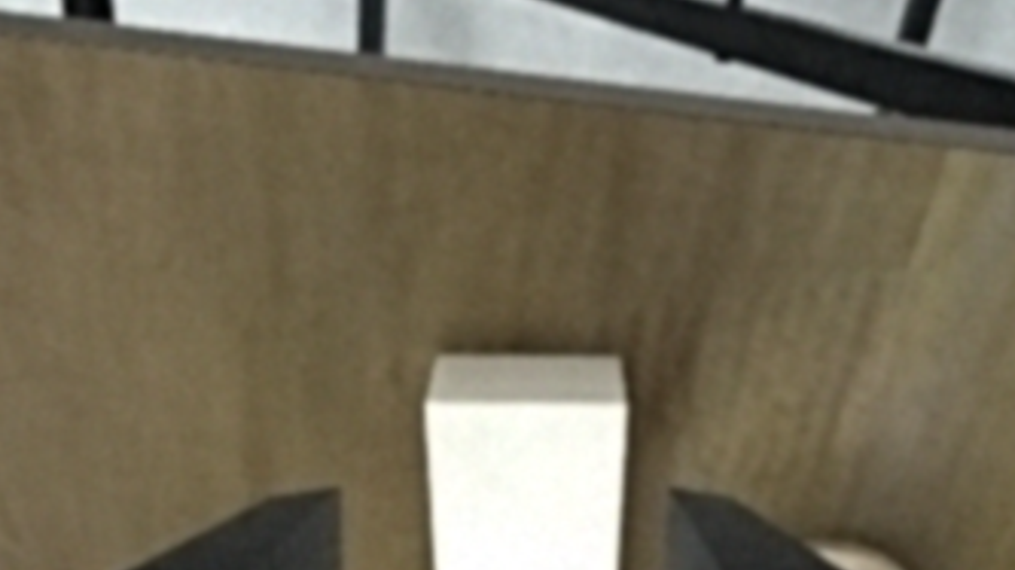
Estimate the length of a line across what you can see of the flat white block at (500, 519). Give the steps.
Physical size ≈ 3.0 cm
Edge pixels: (432, 519), (618, 519)
Size in the image = 618 - 432 = 186 px
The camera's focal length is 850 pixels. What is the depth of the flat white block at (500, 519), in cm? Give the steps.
Distance = focal length * physical size / size in the image = 850 * 3.0 / 186 = 13.7 cm
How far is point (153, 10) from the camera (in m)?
0.800
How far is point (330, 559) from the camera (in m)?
0.111
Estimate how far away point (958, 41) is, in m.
0.804
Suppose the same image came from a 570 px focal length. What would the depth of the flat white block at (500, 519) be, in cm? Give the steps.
Distance = focal length * physical size / size in the image = 570 * 3.0 / 186 = 9.2 cm
